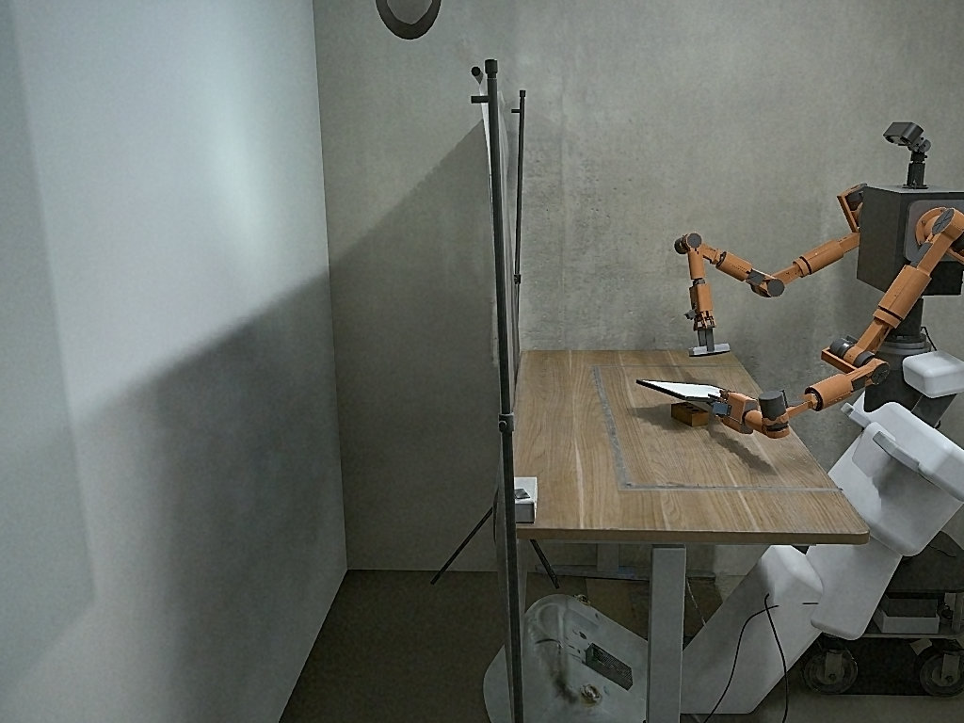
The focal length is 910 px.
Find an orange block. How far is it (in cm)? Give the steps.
Position in the image: (694, 411)
Edges: (671, 405), (707, 423)
Apparent size = sqrt((707 - 671)^2 + (423 - 405)^2) = 40 px
Actual size: about 11.4 cm
Depth = focal length * actual size / apparent size = 910 * 11.4 / 40 = 259.4 cm
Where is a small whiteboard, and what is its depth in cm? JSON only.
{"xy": [682, 392], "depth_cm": 239.2}
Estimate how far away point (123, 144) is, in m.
1.676
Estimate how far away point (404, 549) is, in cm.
347.8
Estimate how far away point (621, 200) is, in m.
3.103
